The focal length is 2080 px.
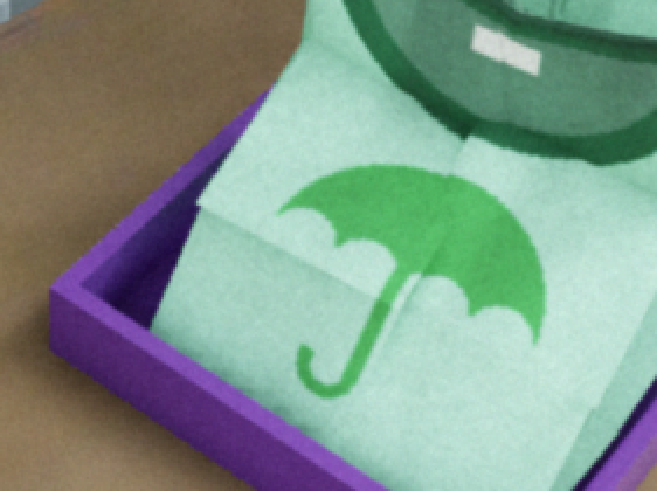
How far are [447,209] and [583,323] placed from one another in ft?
0.212

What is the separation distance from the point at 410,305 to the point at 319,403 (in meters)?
0.051

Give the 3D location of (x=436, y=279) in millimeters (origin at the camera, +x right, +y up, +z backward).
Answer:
(39, -12, -753)

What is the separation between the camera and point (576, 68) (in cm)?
73.0

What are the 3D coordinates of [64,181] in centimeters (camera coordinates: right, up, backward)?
(-11.1, 2.7, -86.9)

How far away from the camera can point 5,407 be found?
0.791m

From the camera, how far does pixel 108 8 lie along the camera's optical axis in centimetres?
94.0

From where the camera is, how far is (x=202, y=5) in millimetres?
947

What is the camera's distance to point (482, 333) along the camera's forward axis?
0.746 metres

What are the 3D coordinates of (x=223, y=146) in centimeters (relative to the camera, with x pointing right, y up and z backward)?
(-4.2, 4.0, -83.8)

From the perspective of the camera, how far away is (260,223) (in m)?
0.759

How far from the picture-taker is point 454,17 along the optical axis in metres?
0.748

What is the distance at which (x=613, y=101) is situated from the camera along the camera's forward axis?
0.731 metres

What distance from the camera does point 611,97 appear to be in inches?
28.76

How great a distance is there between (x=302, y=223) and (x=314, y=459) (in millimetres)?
86
